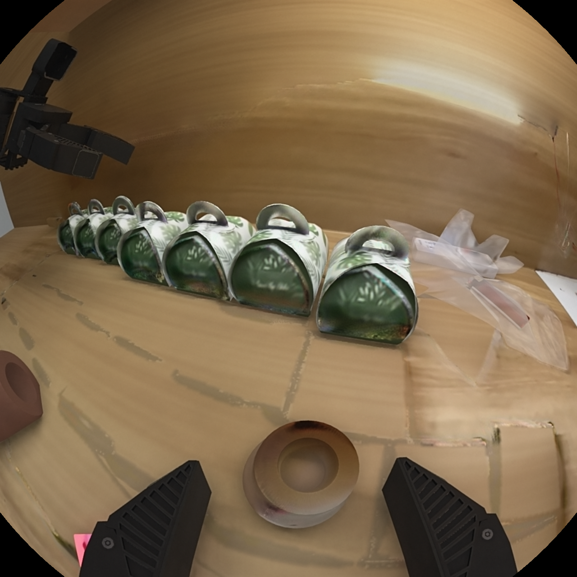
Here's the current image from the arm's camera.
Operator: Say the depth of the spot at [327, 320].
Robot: 17.1 centimeters from the camera.
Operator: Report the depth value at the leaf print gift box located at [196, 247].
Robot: The depth is 20.2 centimeters.
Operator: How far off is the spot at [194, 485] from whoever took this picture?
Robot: Looks like 7.1 centimeters.
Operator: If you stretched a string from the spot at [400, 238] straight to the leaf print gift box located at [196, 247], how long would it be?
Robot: Somewhere around 16.0 centimeters.
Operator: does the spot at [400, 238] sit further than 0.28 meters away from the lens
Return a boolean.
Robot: false
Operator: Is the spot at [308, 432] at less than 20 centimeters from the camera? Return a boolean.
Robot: true
